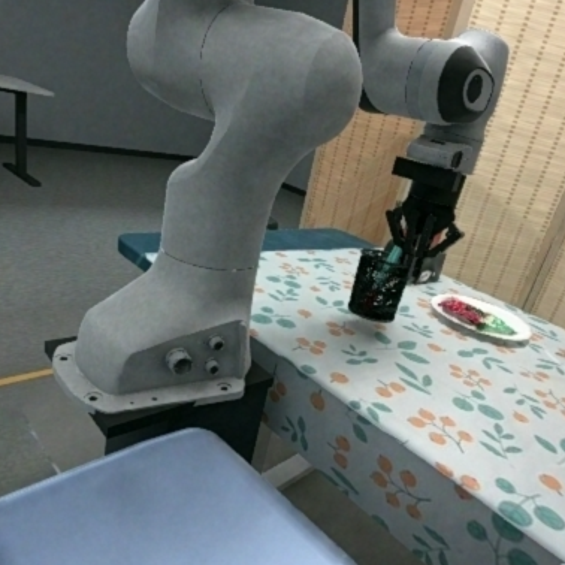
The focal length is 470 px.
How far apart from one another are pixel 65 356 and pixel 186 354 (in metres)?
0.147

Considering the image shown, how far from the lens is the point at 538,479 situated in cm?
50.6

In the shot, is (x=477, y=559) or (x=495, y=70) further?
(x=495, y=70)

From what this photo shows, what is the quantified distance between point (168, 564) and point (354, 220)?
143.4 centimetres

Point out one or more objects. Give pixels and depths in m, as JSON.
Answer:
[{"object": "red snack packet", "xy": [479, 316], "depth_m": 0.925}, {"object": "white plate", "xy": [513, 319], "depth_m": 0.979}, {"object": "black pen holder", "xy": [387, 316], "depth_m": 0.758}]

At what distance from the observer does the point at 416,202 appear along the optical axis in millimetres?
715

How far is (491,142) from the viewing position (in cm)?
137.3

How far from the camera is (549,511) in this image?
0.458m

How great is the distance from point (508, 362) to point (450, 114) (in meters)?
0.449

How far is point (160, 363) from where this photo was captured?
49.3 cm

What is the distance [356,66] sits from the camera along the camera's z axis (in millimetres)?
415

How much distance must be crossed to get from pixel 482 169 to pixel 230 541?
1352 mm

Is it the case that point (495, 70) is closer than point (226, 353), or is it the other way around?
point (226, 353)

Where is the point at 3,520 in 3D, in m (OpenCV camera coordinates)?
(-0.182, 0.157, 0.319)

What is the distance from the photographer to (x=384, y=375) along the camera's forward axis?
65.9 cm

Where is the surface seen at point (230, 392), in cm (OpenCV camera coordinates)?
(-5.7, 12.3, 52.6)

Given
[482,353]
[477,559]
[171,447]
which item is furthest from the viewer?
[482,353]

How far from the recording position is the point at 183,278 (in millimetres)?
501
